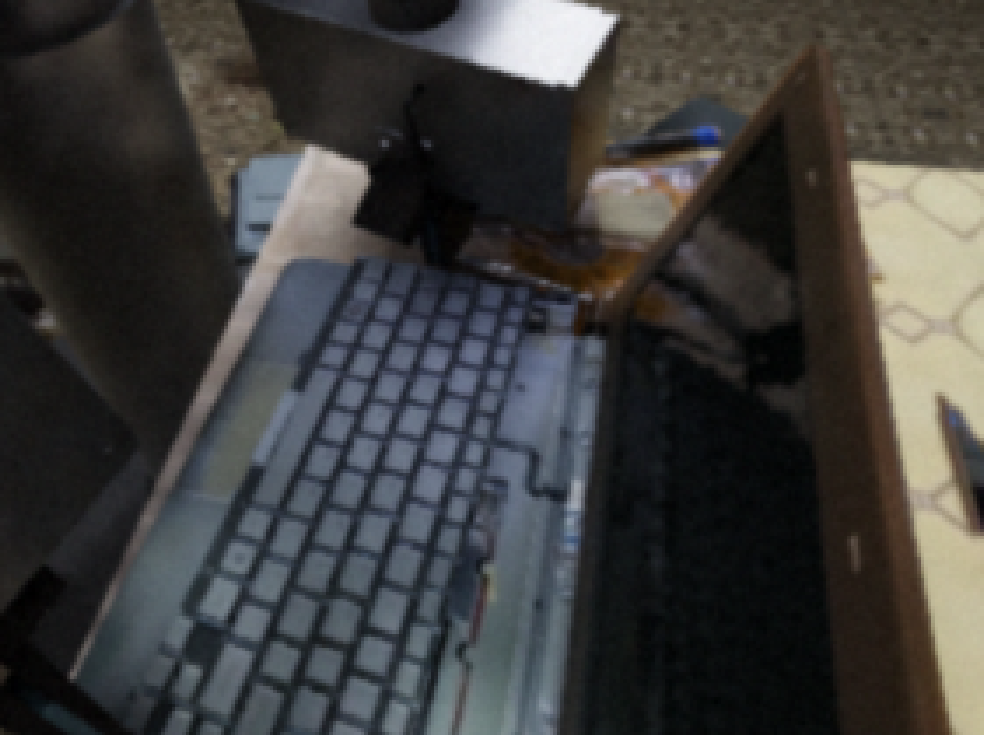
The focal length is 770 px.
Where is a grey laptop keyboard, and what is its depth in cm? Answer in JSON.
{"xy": [330, 607], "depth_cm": 31.1}
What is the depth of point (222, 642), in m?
0.306
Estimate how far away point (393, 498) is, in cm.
34.2
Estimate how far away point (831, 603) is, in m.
0.169
